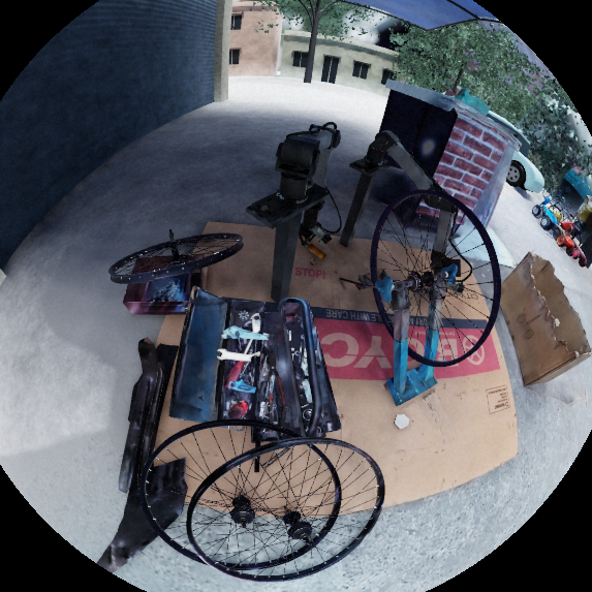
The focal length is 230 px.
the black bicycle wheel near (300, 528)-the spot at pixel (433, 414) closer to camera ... black bicycle wheel near (300, 528)
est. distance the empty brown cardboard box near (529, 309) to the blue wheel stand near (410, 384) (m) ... 0.889
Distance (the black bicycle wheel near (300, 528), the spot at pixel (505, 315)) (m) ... 1.416
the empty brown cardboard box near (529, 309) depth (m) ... 0.801
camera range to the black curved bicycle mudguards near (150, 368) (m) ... 0.611
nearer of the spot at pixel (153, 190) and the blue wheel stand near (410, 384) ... blue wheel stand near (410, 384)
